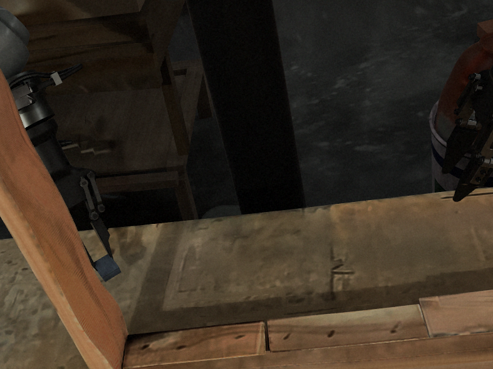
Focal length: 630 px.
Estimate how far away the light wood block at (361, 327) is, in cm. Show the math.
Physical size: about 15.8 cm
Endpoints: (268, 336), (424, 321)
Apparent size = sqrt((424 - 268)^2 + (336 - 321)^2) = 157 px
Distance from the camera = focal length * physical size / apparent size = 630 * 15.8 / 157 = 63.4 cm
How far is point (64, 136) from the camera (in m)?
2.219
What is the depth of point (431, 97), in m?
2.231
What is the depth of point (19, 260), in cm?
96.4
